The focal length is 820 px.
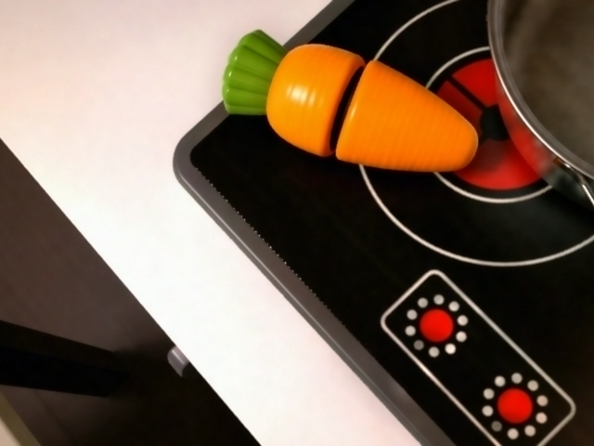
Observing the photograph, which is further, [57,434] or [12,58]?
[57,434]

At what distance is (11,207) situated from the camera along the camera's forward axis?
935 millimetres

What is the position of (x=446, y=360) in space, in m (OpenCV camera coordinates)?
(0.051, 0.047, 0.280)

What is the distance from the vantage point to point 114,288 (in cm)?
89.3

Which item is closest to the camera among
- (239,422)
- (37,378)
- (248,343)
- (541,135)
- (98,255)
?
(541,135)

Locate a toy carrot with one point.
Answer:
(391, 114)

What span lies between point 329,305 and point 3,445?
0.733ft

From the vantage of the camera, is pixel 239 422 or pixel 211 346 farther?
pixel 239 422

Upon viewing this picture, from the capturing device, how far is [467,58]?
1.007 ft

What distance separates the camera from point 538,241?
11.27 inches

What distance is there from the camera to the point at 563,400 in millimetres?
272

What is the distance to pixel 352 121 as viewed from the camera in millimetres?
270

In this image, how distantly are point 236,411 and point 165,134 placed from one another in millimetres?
111

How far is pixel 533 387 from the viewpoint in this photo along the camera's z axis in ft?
0.90

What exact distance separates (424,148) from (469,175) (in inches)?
1.18

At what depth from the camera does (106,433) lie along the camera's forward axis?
854 mm

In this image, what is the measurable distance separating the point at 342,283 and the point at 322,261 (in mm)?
11

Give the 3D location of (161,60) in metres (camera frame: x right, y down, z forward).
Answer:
(-0.055, -0.066, 0.330)
